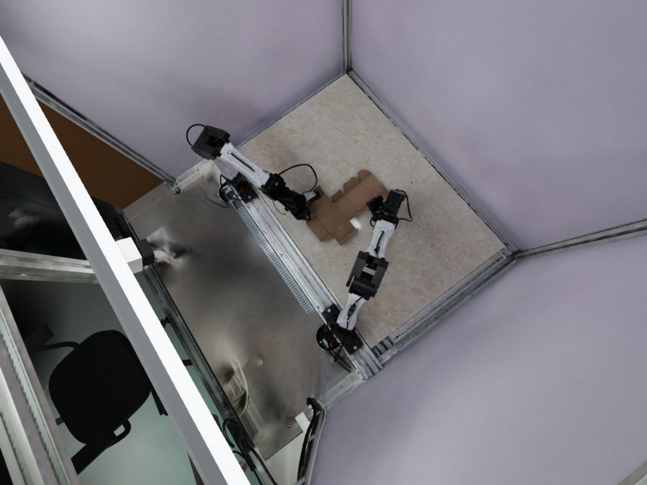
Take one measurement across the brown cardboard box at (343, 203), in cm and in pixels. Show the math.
Actual size ~ 37.3 cm
Opposite edges: (312, 230), (375, 177)
Size in the image = sqrt((375 - 312)**2 + (230 - 177)**2) = 82 px
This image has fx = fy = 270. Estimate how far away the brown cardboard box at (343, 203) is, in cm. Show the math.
Distance = focal length * actual size / size in the image = 270 * 37.3 / 82 = 122.8 cm
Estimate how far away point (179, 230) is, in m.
1.260
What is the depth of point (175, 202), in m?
1.289
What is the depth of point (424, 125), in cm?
116.6
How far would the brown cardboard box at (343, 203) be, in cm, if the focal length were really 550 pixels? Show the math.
Distance = focal length * actual size / size in the image = 550 * 37.3 / 82 = 250.2 cm
